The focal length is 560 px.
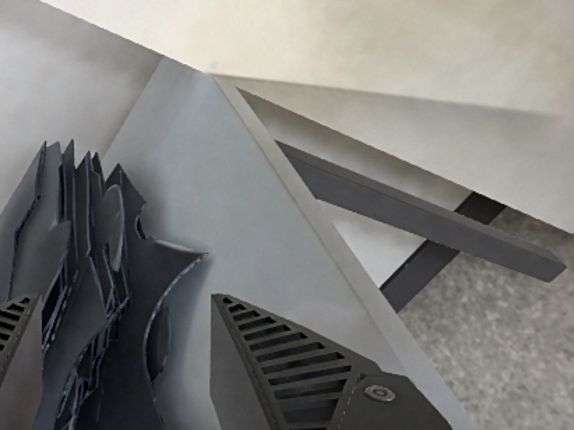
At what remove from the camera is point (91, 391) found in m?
0.434

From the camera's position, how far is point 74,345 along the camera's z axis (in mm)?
369

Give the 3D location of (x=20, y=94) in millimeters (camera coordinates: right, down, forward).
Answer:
(-291, -132, 554)

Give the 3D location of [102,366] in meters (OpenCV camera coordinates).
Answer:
(-0.146, 0.119, 0.434)

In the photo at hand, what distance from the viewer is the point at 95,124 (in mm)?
620

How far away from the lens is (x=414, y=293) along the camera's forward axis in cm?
108.8

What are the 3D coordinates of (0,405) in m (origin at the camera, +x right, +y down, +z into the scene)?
(-0.050, 0.034, 0.093)

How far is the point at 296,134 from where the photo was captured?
75.7cm

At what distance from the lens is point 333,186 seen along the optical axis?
649mm

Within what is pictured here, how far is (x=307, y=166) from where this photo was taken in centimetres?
61.5

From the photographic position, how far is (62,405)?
39.9 centimetres

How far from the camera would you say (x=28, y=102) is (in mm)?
564
